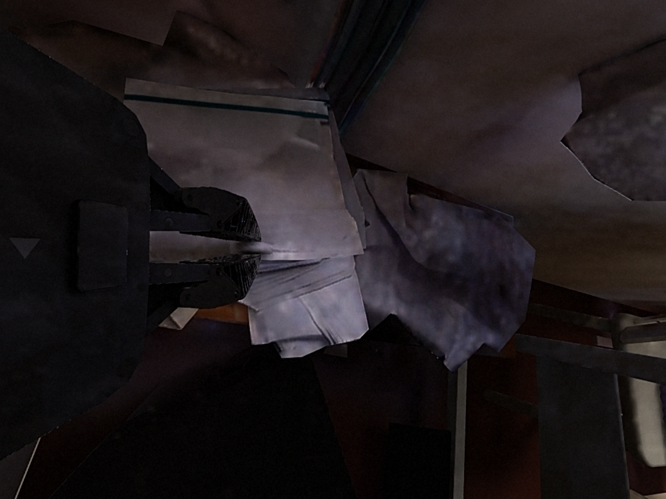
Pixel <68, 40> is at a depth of nine inches.
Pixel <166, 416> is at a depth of fourteen inches.
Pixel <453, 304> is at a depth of sixteen inches.
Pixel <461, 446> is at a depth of twenty-eight inches.
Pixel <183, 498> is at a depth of fourteen inches.
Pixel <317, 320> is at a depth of eleven inches.
